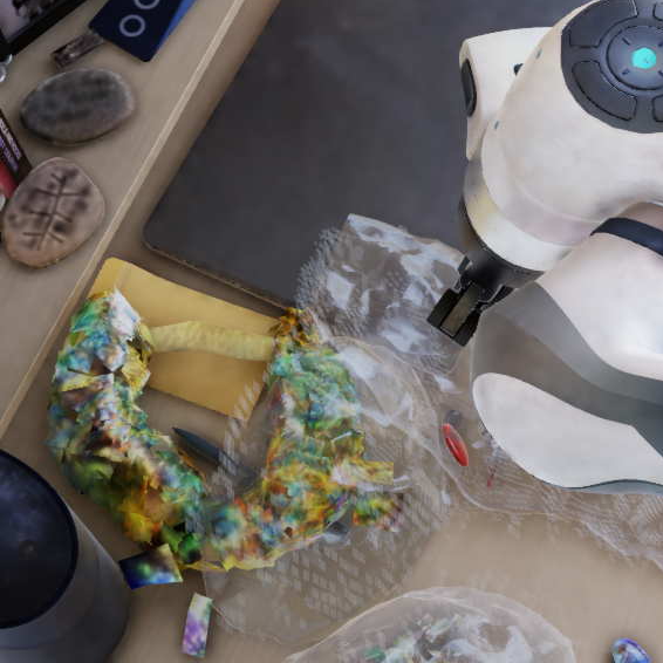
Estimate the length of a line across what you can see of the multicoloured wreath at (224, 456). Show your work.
Actual size ≈ 19.4 cm
Edges: (117, 521), (374, 367)
Size in the image = √((374 − 117)² + (521 − 367)²) = 300 px
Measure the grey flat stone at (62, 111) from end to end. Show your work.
Actual size ≈ 8.5 cm
Edges: (22, 125), (131, 89)
Size in the image = √((131 − 22)² + (125 − 89)²) = 115 px
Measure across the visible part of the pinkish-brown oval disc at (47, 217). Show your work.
Actual size ≈ 8.0 cm
Edges: (10, 255), (87, 178)
Size in the image = √((87 − 10)² + (255 − 178)²) = 109 px
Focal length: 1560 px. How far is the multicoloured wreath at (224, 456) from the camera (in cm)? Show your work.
Depth = focal length × actual size ÷ size in the image = 1560 × 19.4 ÷ 300 = 100.9 cm
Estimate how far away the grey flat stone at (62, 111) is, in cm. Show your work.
Depth = focal length × actual size ÷ size in the image = 1560 × 8.5 ÷ 115 = 115.3 cm
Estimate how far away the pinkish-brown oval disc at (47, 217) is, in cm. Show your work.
Depth = focal length × actual size ÷ size in the image = 1560 × 8.0 ÷ 109 = 114.5 cm
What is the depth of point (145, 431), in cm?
105.1
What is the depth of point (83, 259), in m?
1.127
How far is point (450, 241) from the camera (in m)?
1.113
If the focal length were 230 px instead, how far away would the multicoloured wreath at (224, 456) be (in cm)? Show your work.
Depth = focal length × actual size ÷ size in the image = 230 × 19.4 ÷ 300 = 14.9 cm
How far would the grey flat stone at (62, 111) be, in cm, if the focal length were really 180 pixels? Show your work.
Depth = focal length × actual size ÷ size in the image = 180 × 8.5 ÷ 115 = 13.3 cm
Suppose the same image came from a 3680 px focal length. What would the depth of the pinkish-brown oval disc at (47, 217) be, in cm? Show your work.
Depth = focal length × actual size ÷ size in the image = 3680 × 8.0 ÷ 109 = 270.1 cm
